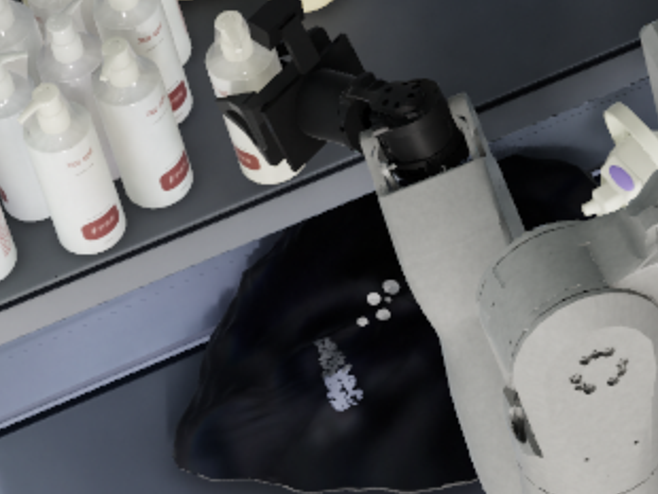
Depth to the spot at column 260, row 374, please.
It's about 16.0 feet away.
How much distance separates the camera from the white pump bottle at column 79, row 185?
Around 14.3 feet.
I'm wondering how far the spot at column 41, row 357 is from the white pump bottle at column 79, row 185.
That's roughly 2.0 feet.
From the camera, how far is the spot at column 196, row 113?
About 14.8 feet from the camera.
